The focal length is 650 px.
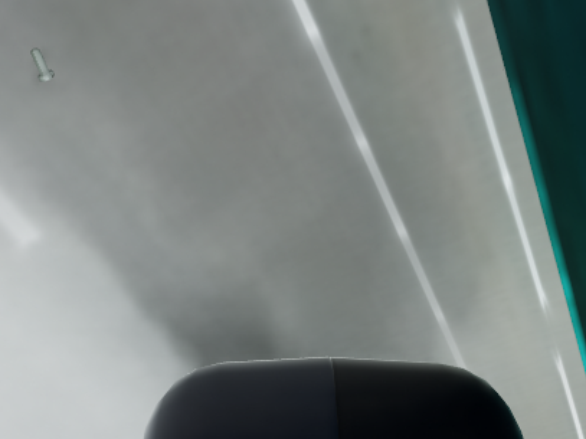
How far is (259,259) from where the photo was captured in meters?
0.14

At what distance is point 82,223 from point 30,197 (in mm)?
12

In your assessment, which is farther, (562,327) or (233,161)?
(562,327)

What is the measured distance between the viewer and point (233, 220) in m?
0.14

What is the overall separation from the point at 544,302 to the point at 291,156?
7.3cm

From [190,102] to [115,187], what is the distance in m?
0.03

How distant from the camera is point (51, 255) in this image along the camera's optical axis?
0.463 feet

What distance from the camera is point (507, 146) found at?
0.419 ft

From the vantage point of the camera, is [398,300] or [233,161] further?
[398,300]

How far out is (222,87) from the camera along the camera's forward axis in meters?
0.12

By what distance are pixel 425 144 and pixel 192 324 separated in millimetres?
70

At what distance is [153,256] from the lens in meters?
0.14

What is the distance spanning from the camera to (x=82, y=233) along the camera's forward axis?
0.452ft

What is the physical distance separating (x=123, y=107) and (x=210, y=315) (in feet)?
0.19

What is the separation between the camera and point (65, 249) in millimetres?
140

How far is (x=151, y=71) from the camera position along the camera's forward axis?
0.12 meters

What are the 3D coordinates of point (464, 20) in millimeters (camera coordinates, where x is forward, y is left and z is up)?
(112, -29, 34)

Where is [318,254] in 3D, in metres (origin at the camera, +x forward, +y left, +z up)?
(0.143, -0.006, -0.008)

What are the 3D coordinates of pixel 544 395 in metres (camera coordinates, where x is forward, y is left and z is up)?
(0.176, -0.068, -0.048)

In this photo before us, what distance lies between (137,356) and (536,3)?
0.391 feet
